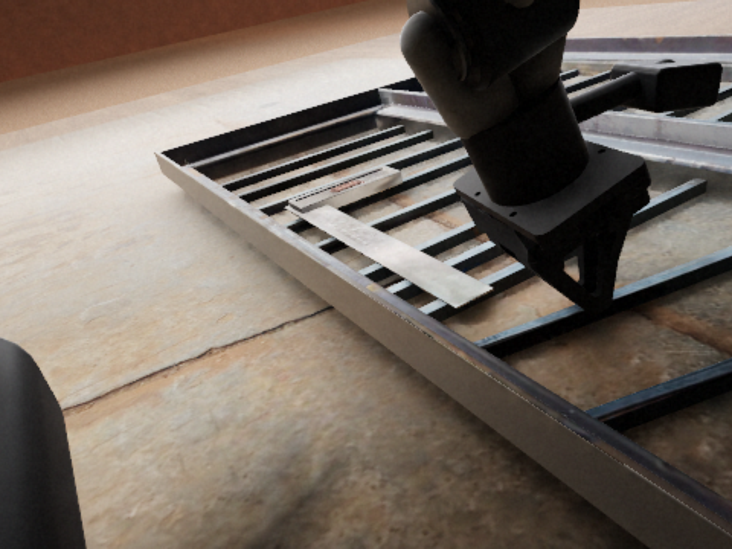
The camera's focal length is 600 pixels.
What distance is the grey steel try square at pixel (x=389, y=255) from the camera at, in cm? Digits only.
47.8
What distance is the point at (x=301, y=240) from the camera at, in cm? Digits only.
50.8
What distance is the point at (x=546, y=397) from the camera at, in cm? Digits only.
27.1
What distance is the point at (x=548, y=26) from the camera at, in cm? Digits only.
23.1
